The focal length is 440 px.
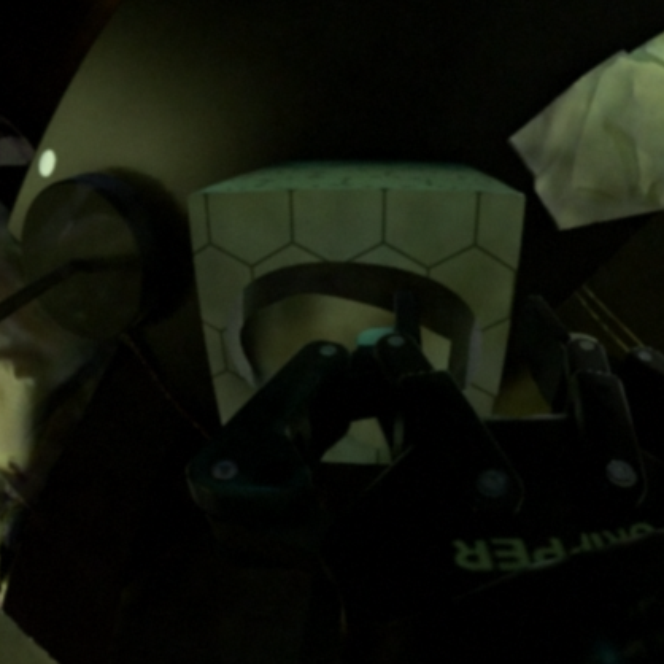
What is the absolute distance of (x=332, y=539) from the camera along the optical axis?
0.223 ft

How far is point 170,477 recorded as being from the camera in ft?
4.542

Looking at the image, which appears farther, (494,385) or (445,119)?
(445,119)

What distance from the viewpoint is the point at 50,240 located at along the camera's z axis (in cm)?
26.0

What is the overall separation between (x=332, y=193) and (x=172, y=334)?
0.226 meters

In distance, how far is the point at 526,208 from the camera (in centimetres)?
24.0

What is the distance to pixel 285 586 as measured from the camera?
0.572 m

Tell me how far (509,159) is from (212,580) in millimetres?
966

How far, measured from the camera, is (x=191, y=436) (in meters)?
1.273

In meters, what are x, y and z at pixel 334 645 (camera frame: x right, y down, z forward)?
(-0.007, 0.343, 0.395)

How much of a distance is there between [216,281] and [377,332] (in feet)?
0.190

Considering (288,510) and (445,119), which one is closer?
(288,510)

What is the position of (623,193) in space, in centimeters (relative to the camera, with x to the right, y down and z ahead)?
(17.8, -8.5, 21.7)

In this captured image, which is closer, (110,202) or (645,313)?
(110,202)

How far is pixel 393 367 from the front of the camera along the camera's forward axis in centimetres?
10.7

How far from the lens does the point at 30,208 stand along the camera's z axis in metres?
0.251

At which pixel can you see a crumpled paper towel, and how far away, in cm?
(591, 173), 21.6 cm

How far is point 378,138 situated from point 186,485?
142.2 centimetres
